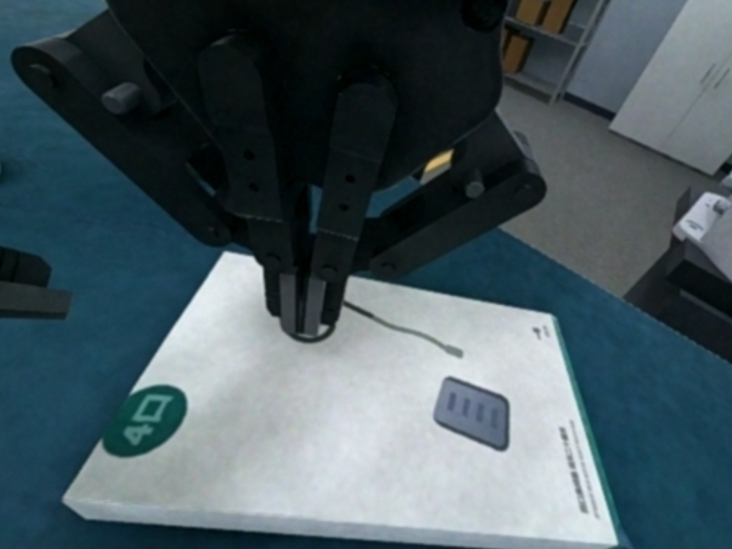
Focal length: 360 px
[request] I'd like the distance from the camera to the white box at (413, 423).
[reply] 154 millimeters or so.
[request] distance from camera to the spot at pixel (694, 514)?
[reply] It's roughly 160 millimeters from the lens.
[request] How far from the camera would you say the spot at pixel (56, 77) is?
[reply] About 88 millimeters.
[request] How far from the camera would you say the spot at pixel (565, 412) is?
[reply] 163 millimeters from the camera.
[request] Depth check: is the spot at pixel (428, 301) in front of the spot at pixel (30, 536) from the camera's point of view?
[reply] no
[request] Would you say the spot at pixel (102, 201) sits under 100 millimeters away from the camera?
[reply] no
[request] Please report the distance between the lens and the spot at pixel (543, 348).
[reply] It's 186 millimeters away.
